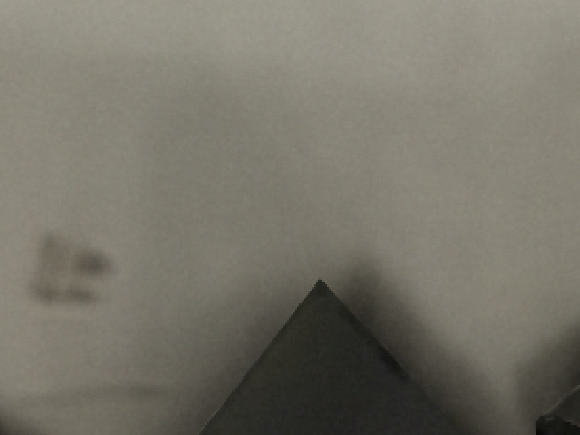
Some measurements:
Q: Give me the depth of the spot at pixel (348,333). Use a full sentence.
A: In camera coordinates, the spot at pixel (348,333) has a depth of 0.16 metres.
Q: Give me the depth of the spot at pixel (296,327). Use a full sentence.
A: In camera coordinates, the spot at pixel (296,327) has a depth of 0.16 metres.
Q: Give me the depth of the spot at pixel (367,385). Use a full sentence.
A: In camera coordinates, the spot at pixel (367,385) has a depth of 0.16 metres.
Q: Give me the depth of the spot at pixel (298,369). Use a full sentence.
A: In camera coordinates, the spot at pixel (298,369) has a depth of 0.15 metres.
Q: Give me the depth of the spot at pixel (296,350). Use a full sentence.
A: In camera coordinates, the spot at pixel (296,350) has a depth of 0.16 metres.
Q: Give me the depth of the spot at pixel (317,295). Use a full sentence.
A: In camera coordinates, the spot at pixel (317,295) has a depth of 0.16 metres.
